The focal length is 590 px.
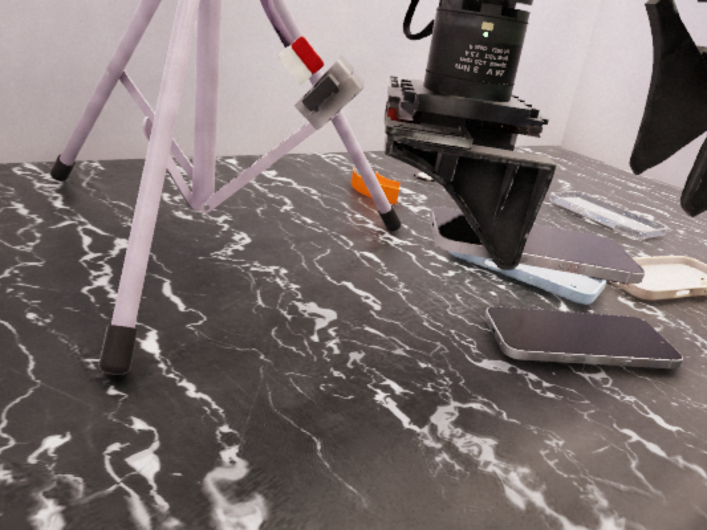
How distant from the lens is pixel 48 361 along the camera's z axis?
36.6 centimetres

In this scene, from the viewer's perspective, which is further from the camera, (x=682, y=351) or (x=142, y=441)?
(x=682, y=351)

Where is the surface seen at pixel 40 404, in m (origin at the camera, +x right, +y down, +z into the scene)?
(-0.171, 0.076, 0.331)

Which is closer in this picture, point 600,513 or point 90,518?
point 90,518

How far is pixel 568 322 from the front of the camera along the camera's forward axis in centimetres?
48.4

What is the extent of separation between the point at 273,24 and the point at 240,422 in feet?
0.77

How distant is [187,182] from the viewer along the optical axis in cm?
69.7

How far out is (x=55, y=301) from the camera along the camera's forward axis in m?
0.43

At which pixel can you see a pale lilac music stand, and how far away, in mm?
(179, 51), 396 mm

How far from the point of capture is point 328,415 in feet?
1.16

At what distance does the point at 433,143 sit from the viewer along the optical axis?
33.6cm

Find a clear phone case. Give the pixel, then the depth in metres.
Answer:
(572, 200), 0.853 metres

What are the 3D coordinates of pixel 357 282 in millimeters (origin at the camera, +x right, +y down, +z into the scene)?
(4, 16, 520)

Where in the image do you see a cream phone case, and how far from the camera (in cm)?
(669, 284), 60.8 cm

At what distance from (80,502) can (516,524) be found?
21.0 cm

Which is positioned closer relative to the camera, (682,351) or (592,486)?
(592,486)

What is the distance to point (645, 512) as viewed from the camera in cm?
31.6

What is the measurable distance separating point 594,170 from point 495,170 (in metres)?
0.82

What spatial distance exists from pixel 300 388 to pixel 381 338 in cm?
9.0

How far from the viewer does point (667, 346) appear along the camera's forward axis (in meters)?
0.47

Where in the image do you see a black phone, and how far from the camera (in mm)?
(614, 261), 404 mm
